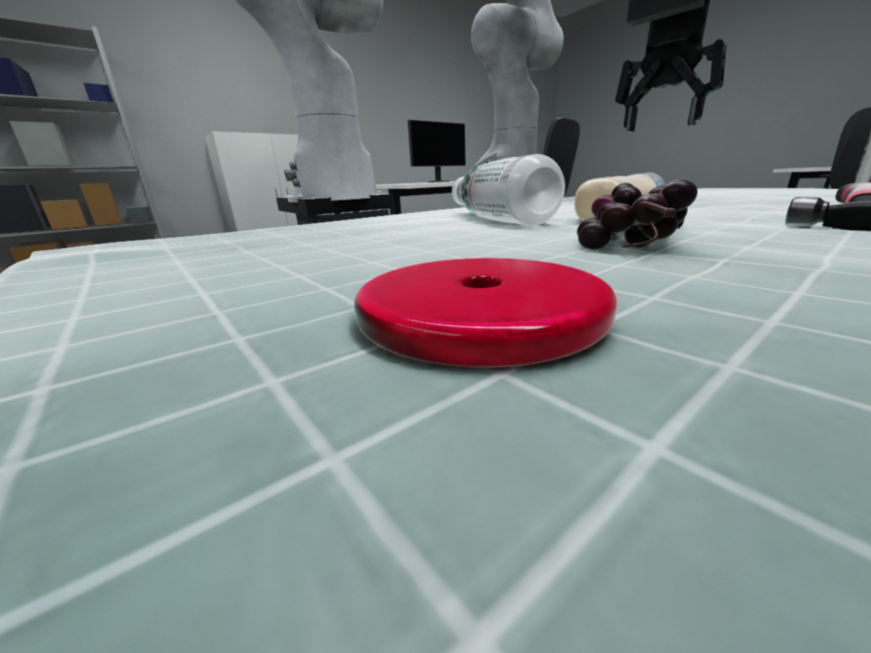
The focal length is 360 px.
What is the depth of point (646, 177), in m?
0.414
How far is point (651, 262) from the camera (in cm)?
21.3
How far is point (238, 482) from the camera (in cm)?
6.5
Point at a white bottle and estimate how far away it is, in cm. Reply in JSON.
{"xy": [532, 203], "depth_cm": 36.3}
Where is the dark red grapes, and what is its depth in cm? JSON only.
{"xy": [619, 217], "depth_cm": 23.5}
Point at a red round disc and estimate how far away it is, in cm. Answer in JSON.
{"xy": [527, 294], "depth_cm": 12.2}
